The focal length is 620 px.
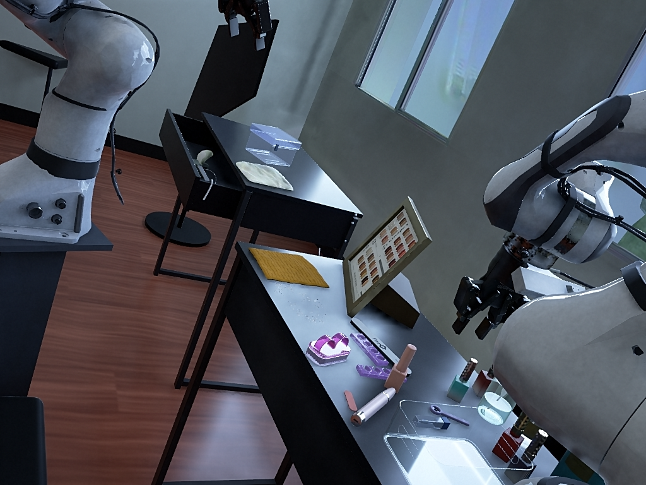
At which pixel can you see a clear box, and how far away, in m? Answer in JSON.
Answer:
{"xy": [268, 148], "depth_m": 2.051}

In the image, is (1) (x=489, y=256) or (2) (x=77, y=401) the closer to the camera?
(2) (x=77, y=401)

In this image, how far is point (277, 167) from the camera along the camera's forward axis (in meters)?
2.09

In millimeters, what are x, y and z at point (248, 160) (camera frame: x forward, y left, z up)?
(2017, 243, 265)

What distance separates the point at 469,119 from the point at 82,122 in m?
2.08

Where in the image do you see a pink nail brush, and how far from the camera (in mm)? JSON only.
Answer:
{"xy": [332, 346], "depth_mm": 1061}

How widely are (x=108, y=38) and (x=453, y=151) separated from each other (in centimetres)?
211.9

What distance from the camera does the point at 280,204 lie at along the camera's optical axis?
1851 mm

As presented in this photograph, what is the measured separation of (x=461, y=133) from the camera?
281.0 centimetres

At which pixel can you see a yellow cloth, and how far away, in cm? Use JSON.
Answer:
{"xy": [275, 269], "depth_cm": 130.3}

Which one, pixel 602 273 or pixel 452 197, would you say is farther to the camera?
pixel 452 197

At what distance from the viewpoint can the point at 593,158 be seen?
2.403 feet

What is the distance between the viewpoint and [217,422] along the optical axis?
1.96 meters

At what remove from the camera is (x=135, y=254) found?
275.6 cm

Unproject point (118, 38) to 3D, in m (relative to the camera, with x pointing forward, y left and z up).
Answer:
(0.930, 0.306, 0.306)

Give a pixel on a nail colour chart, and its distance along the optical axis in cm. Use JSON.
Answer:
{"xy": [388, 244], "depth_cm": 135.6}

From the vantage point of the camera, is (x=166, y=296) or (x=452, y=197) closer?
(x=166, y=296)

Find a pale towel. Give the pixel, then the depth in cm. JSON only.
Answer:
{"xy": [269, 174], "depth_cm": 192.1}

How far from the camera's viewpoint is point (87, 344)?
206.3 cm

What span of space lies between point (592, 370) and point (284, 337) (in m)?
0.74

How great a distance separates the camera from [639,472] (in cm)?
43.5

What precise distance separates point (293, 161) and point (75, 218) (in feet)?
4.03
